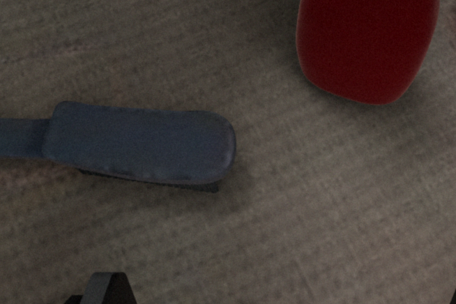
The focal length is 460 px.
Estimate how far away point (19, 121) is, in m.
0.270
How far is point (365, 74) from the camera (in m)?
0.257
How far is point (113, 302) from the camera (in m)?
0.108
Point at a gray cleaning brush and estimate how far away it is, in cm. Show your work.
Pixel: (93, 141)
Edges: (78, 170), (86, 103)
Size in pixels = √((86 - 78)² + (170 - 103)²) = 67 px
Physical size ≈ 3.8 cm
Depth = focal length · physical size / size in pixels = 460 · 3.8 / 67 = 26.1 cm
